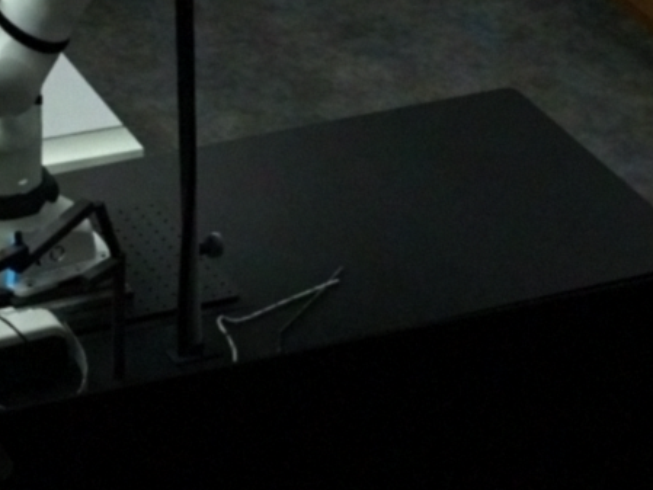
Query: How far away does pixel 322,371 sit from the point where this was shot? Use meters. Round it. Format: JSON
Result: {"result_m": 2.9}
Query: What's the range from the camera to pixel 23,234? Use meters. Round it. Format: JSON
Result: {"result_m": 4.4}
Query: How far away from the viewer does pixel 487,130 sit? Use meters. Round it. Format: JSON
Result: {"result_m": 5.0}
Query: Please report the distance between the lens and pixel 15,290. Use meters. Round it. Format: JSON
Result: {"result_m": 4.4}
